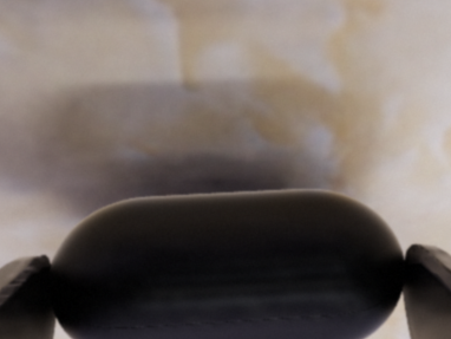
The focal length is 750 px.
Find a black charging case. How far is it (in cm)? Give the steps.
Position in the image: (241, 260)
Edge pixels: (48, 287), (404, 268)
Size in pixels = sqrt((404 - 48)^2 + (287 - 268)^2) = 357 px
Real size ≈ 6.5 cm
Distance from the camera = focal length * real size / size in pixels = 750 * 6.5 / 357 = 13.7 cm
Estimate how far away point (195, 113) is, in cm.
14.2
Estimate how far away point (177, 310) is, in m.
0.13
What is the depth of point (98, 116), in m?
0.14
